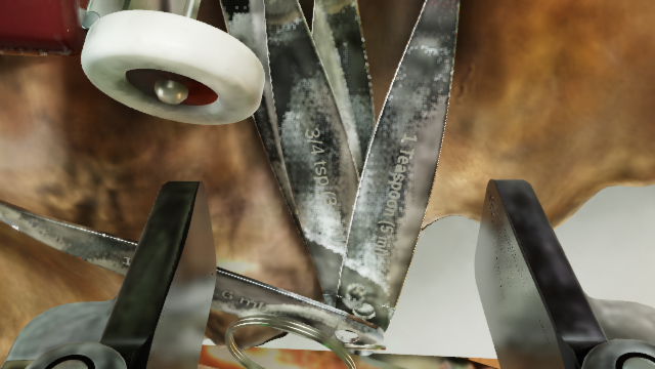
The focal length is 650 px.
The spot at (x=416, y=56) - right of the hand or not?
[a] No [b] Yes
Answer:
[b] Yes
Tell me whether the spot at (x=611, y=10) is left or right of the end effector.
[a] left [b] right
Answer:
[b] right
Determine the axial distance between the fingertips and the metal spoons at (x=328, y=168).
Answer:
1.0 centimeters
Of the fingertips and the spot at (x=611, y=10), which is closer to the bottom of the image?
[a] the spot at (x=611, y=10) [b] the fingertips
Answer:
[b] the fingertips
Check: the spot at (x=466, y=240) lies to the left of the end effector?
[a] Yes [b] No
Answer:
[b] No
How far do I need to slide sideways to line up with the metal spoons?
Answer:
left by 0.3 centimeters
